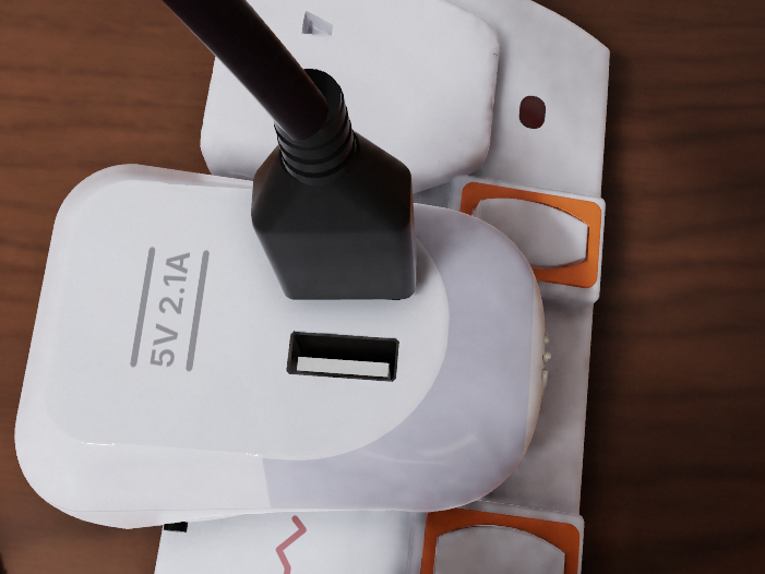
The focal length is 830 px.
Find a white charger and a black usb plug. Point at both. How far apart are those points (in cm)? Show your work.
White charger: at (111, 402), depth: about 10.0 cm
Black usb plug: at (345, 227), depth: about 8.1 cm
Difference in the image plane: about 3.3 cm
Depth difference = 10.0 - 8.1 = 1.9 cm
Total distance = sqrt(difference in the image plane^2 + depth difference^2) = sqrt(3.3^2 + 1.9^2) = 3.8 cm
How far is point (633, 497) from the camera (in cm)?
15.0
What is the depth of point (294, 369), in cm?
10.3
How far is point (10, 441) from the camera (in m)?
0.16
